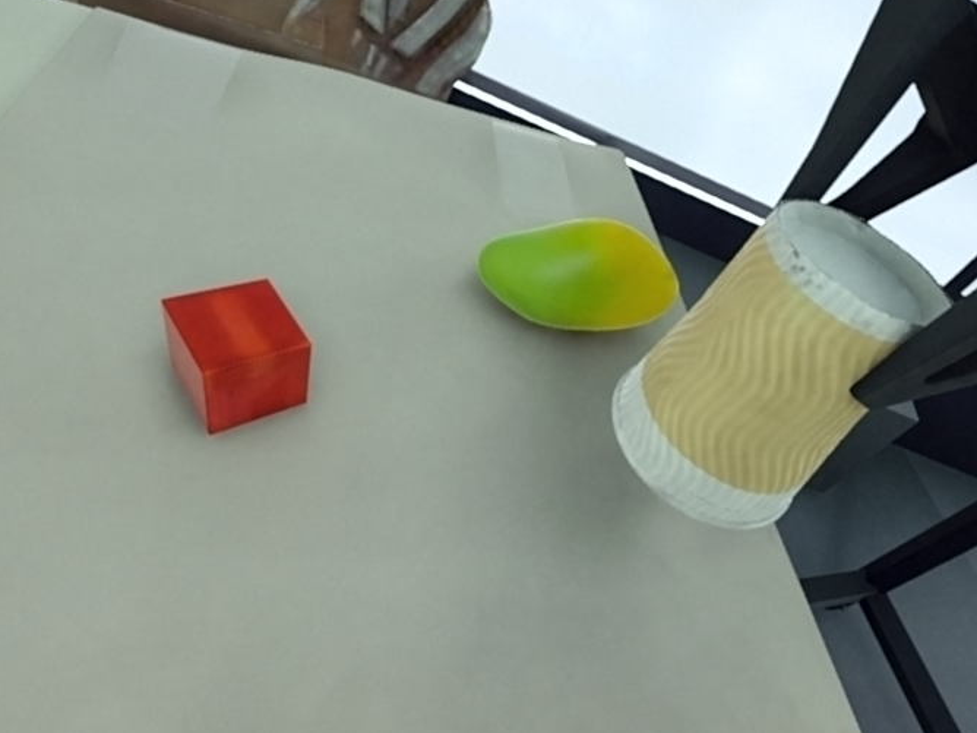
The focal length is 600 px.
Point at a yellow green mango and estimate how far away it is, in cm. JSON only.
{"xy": [552, 268], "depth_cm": 30.9}
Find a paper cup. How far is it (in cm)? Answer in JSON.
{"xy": [739, 385], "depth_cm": 16.2}
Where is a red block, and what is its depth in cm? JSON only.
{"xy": [211, 351], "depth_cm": 21.3}
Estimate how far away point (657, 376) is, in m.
0.186
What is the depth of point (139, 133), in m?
0.328
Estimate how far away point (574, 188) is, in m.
0.458
